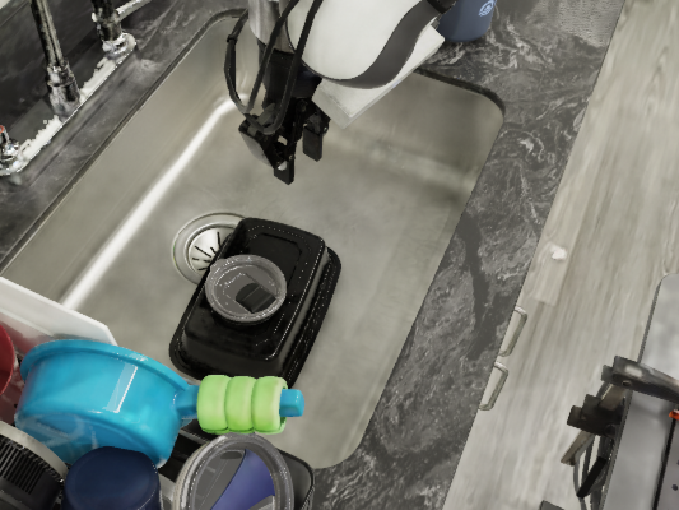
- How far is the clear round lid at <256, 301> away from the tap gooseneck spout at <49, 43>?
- 34.2 centimetres
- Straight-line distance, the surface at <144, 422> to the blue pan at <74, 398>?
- 4.4 centimetres
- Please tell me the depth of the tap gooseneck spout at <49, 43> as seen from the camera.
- 83.9 centimetres
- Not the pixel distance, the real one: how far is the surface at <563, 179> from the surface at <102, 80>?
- 143.9 centimetres
